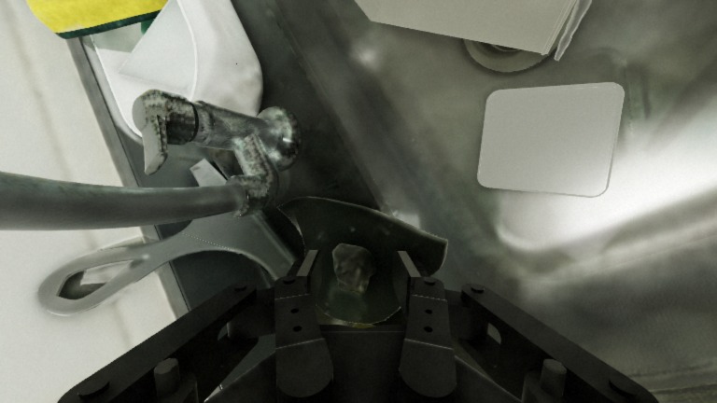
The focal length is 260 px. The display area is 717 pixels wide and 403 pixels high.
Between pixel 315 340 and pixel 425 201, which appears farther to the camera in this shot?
pixel 425 201

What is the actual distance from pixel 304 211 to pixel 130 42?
234mm

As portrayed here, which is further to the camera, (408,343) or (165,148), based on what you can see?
(165,148)

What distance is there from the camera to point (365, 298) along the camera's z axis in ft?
0.59

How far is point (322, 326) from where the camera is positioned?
84 millimetres

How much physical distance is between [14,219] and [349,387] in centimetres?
10.0

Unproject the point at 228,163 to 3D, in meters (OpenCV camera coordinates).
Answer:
(-0.127, -0.037, 0.248)

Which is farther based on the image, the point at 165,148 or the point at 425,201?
the point at 425,201

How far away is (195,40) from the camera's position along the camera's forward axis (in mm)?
164

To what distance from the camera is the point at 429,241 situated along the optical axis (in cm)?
15.4

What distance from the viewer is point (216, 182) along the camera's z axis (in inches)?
8.98

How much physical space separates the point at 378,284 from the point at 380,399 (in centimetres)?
11.6

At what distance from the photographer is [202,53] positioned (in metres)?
0.17

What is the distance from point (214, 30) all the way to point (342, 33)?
0.18 metres

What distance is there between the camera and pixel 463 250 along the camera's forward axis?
0.27 meters

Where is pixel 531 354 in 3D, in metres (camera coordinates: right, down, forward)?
(0.052, 0.046, 0.076)

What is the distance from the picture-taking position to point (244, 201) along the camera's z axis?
0.15m
